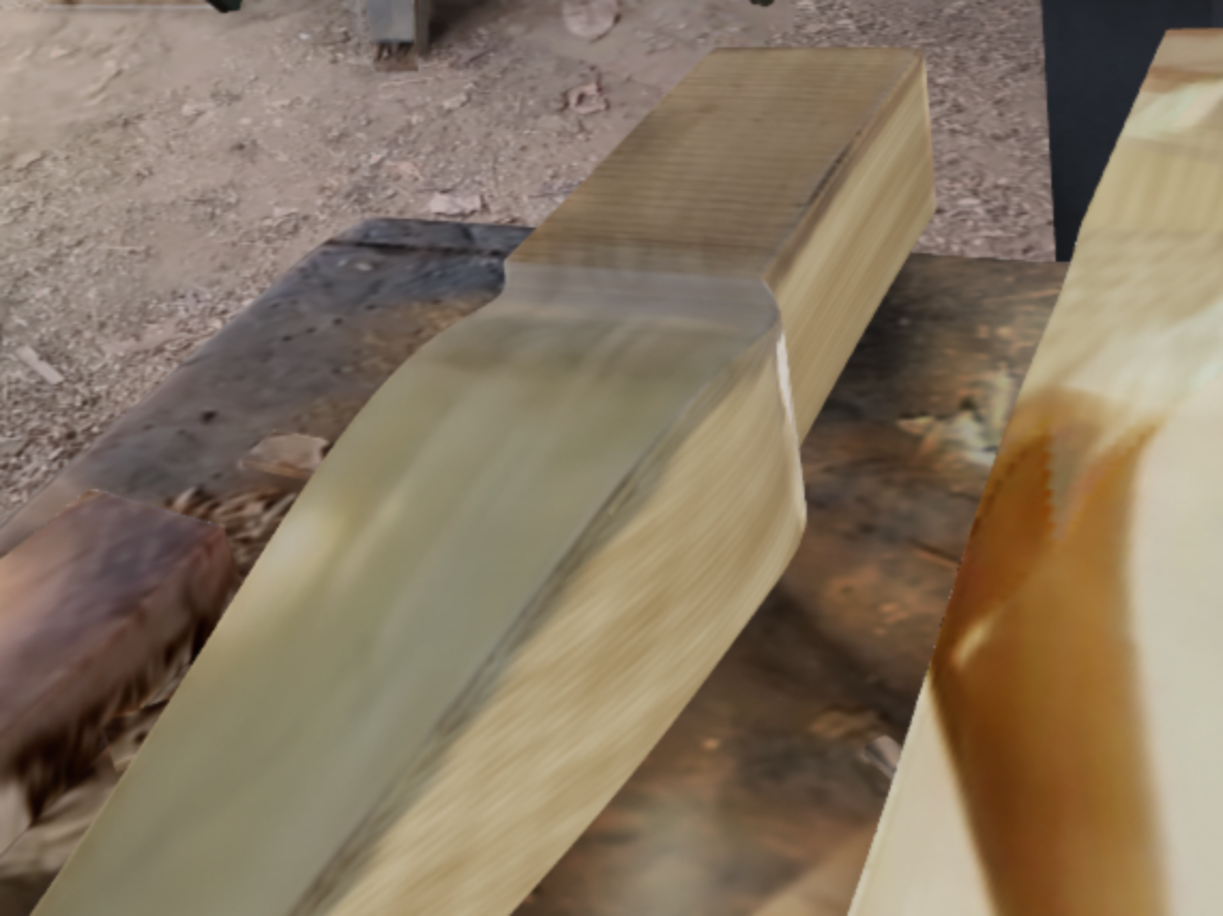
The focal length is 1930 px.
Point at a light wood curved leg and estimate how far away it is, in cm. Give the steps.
Location: (580, 612)
Endpoints: (311, 478), (661, 735)
Size in pixels = sqrt((661 - 311)**2 + (735 - 478)**2) = 434 px
True size ~ 6.7 cm
Distance = focal length * true size / size in pixels = 1930 * 6.7 / 434 = 29.8 cm
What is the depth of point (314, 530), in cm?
29.9
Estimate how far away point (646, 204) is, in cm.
40.9
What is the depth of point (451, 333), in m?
0.330
